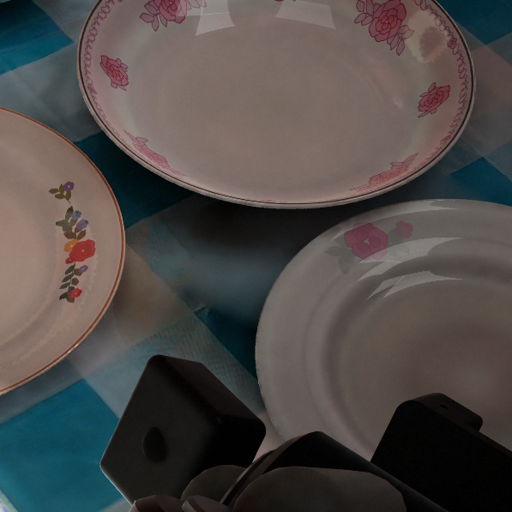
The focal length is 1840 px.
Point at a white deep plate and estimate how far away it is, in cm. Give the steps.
Pixel: (355, 47)
Edges: (76, 64), (475, 80)
Size in the image = √((475 - 76)² + (80 - 64)²) = 399 px
Actual size ≈ 17.8 cm
Distance from the camera = focal length · actual size / size in the image = 1840 · 17.8 / 399 = 82.1 cm
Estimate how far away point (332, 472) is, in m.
0.395
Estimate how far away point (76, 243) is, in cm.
76.4
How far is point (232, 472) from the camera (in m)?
0.441
